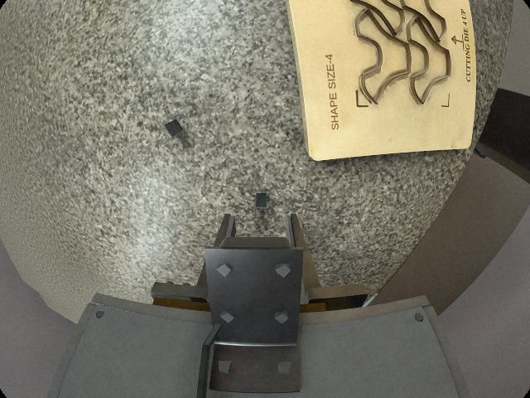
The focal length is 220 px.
Between the point at (365, 41) and the point at (158, 22), the end effector is closest to the point at (365, 41).
The point at (36, 123) lies at roughly 16 cm from the camera.
Measured in the wrist cam image, the point at (36, 123)'s vertical distance from the end effector's aim line is 9 cm up.
In this image, the point at (36, 123) sits on the gripper's left.
